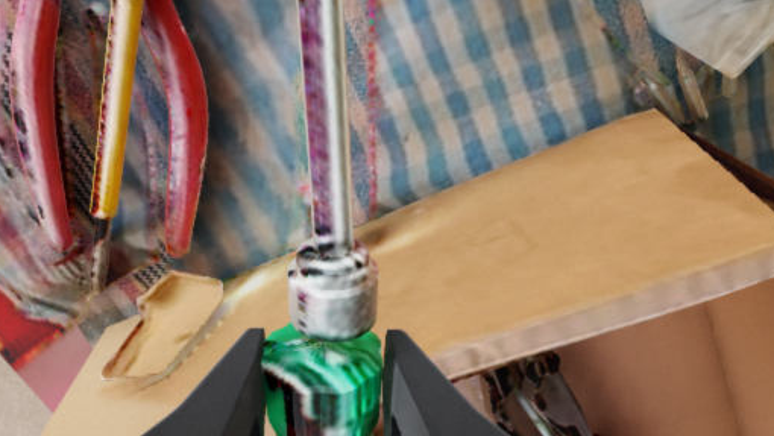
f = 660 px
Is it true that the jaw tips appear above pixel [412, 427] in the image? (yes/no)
yes
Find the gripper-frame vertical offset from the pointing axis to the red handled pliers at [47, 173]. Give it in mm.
down: 14
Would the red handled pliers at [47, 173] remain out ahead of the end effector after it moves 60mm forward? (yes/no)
yes
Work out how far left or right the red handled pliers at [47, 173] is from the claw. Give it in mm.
left: 90
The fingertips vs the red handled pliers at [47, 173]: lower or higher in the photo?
lower
